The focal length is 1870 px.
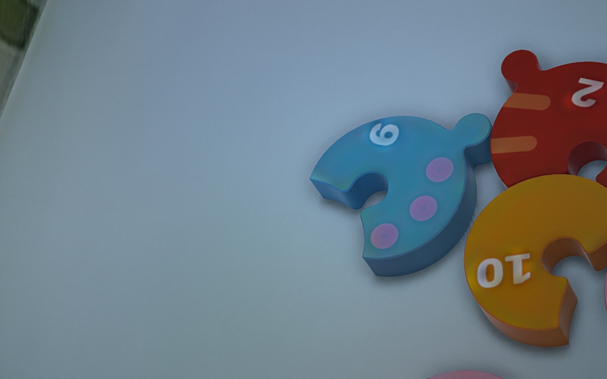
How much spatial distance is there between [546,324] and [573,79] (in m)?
0.081

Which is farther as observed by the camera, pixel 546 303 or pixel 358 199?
pixel 358 199

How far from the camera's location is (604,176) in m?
0.543

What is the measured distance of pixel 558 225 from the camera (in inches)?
21.27

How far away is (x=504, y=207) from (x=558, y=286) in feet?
0.105

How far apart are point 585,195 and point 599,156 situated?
0.81 inches

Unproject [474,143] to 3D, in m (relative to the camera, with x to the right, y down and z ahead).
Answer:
(0.052, -0.014, 0.564)

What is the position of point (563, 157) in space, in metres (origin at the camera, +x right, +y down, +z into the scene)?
(0.076, -0.010, 0.551)

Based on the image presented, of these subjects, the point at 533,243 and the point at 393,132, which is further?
the point at 393,132

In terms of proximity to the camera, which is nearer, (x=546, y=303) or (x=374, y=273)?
(x=546, y=303)

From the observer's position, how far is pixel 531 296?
53.2 cm

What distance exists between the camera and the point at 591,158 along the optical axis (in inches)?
22.02

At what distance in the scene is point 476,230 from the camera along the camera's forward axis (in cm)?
54.9

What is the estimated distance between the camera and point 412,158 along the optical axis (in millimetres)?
570

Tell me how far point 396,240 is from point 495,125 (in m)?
0.047

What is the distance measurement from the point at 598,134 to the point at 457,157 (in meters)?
0.043

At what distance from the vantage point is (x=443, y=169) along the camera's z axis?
0.564 metres

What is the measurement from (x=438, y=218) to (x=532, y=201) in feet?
0.094

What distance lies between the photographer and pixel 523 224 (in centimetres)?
54.5

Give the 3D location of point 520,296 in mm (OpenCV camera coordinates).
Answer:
(62, 31, 533)

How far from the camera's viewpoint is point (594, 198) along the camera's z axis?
21.27 inches
